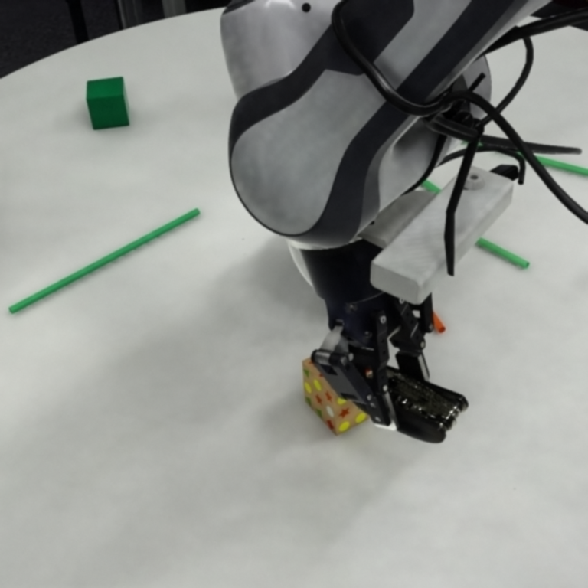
<question>What is the distance between the camera and the green straw at 119,252? Tell me briefly.</question>
<answer>1085 mm.</answer>
<question>Length of the straight line joining the green straw at 119,252 and the green cube at 100,92? Tell me briefly.</question>
<answer>Looks like 295 mm.</answer>
<question>Estimate the camera's range to the green cube at 100,92. Tell me briefly.</question>
<answer>1273 mm from the camera.</answer>
<question>Say the depth of pixel 544,413. Tell me briefly.</question>
<answer>About 881 mm.</answer>
<question>Can you tell how far pixel 540,140 is from the camera? Tell me briefly.</question>
<answer>Roughly 1211 mm from the viewpoint.</answer>
<question>Out of pixel 207,129 and pixel 235,304, which is closer in? Tell me briefly.</question>
<answer>Pixel 235,304, by the look of it.</answer>
<question>Which of these is closer to the viewer: pixel 199,45 or pixel 488,39? Answer in a sentence.</question>
<answer>Pixel 488,39 is in front.</answer>
<question>What distance separates pixel 196,208 from the camera? Answer in a sentence.</question>
<answer>That's 1136 mm.</answer>
